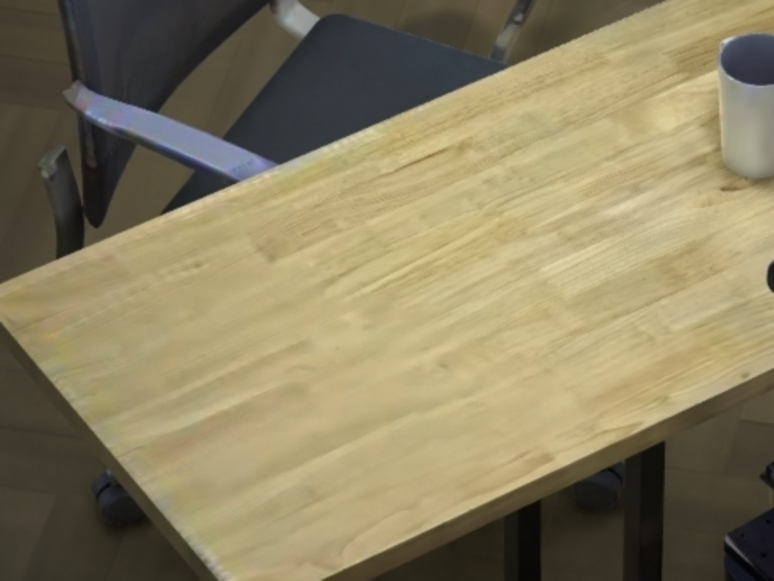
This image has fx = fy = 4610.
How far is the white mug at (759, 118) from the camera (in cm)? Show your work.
True size ≈ 14.5 cm
Endpoints: (759, 33), (759, 177)
Apparent size = 177 - 33 = 144 px
Distance from the camera = focal length × true size / apparent size = 4610 × 14.5 / 144 = 464.2 cm
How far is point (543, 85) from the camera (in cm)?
470.7
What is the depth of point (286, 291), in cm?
447.2
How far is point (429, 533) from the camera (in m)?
4.24
